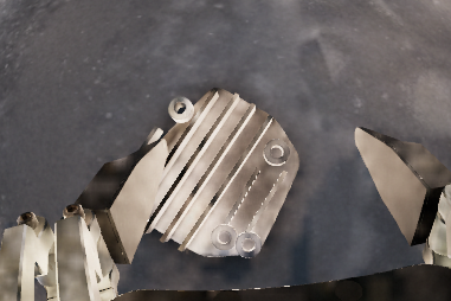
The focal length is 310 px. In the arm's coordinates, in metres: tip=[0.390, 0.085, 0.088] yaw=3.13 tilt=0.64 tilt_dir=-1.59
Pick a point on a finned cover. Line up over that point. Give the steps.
Finned cover: pixel (242, 178)
Where the gripper would land: (259, 145)
Offset right in the picture ≈ -0.010 m
Offset up in the picture ≈ -0.016 m
Picture right, in the arm's axes = (cos(yaw), sin(yaw)) = (cos(3.13), sin(3.13)) = (-1.000, 0.012)
Picture up, in the arm's axes = (-sin(yaw), cos(yaw)) = (-0.012, -1.000)
Move = offset right * picture right + offset up * picture up = -0.010 * (-1.000, 0.012) + (-0.016) * (-0.012, -1.000) = (0.010, 0.016) m
New position = tip + move = (0.390, 0.085) + (0.010, 0.016) = (0.400, 0.101) m
Length of the move = sqrt(0.010^2 + 0.016^2) = 0.019 m
Lined up before the move (within 0.02 m)? 0.019 < 0.02, so yes
